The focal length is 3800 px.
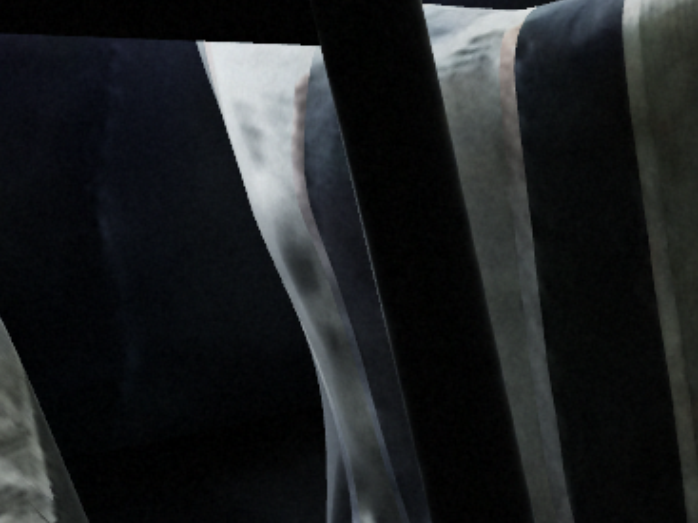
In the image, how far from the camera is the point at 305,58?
2.34 meters

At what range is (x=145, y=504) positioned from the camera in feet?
8.69

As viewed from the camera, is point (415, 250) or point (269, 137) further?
point (269, 137)

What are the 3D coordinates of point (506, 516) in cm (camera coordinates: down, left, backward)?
(7.9, -4.9, -117.2)

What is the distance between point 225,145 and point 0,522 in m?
0.34

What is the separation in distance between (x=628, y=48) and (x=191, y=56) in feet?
1.28

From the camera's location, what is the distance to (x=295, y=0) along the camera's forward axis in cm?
111.3

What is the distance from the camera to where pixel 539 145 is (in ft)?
7.41

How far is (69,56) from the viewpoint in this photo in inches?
99.15

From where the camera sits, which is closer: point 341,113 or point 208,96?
point 341,113

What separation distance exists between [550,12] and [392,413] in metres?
0.26

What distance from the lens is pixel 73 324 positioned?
2.56 metres

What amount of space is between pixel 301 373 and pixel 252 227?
118mm

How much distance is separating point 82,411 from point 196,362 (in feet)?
0.28

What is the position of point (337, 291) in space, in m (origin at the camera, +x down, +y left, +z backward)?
(0.019, 0.007, -2.325)

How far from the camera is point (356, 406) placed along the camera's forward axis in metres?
2.34

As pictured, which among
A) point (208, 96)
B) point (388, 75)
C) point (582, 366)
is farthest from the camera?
point (208, 96)

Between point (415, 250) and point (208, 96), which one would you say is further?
point (208, 96)

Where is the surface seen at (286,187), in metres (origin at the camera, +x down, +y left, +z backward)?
(-0.045, 0.038, -2.330)

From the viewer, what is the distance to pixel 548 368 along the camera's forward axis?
2274 millimetres

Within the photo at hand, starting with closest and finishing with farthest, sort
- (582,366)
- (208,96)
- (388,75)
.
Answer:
(388,75) → (582,366) → (208,96)

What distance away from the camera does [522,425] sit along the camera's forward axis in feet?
7.50

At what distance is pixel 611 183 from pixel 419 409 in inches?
43.32
